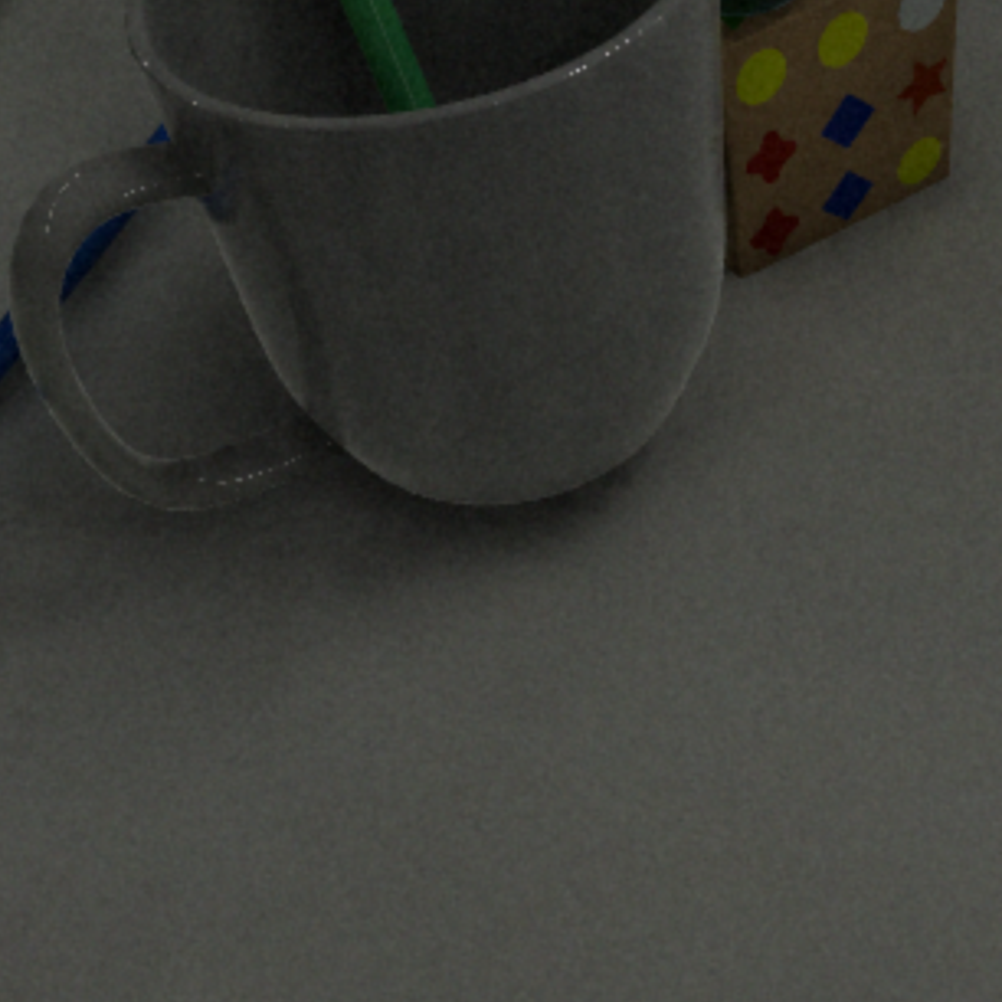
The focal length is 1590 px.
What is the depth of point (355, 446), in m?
0.29
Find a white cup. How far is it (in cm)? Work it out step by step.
Location: (561, 302)
Opposite edges: (88, 157), (723, 144)
Apparent size = √((723 − 88)² + (157 − 144)²) = 635 px
Real size ≈ 9.9 cm
Depth = focal length × real size ÷ apparent size = 1590 × 9.9 ÷ 635 = 24.8 cm
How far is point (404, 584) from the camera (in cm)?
30.2
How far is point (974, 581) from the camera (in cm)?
28.3
